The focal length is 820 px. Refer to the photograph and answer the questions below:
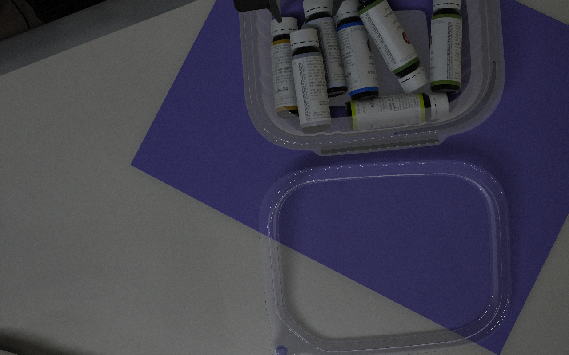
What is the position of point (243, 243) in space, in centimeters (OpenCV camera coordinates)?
(-3.3, 5.3, 66.0)

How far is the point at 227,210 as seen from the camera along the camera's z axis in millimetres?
662

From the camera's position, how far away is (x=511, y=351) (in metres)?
0.642

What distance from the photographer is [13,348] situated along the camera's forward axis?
66.2 centimetres

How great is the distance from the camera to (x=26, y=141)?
2.220 ft

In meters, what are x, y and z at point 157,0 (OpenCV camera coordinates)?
(-0.106, -0.148, 0.688)

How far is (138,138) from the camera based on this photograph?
672 millimetres

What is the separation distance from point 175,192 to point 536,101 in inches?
11.74

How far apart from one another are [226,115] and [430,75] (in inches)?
6.51

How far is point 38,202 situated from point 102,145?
70 millimetres

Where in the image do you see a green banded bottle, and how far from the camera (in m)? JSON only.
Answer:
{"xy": [448, 25], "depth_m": 0.639}

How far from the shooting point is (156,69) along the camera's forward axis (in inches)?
26.64

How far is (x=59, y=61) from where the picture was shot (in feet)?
2.235

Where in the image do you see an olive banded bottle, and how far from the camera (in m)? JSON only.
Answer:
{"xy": [390, 34], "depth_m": 0.632}

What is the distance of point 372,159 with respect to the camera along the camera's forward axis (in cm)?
65.9

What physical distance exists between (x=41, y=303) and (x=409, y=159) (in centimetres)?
31.8
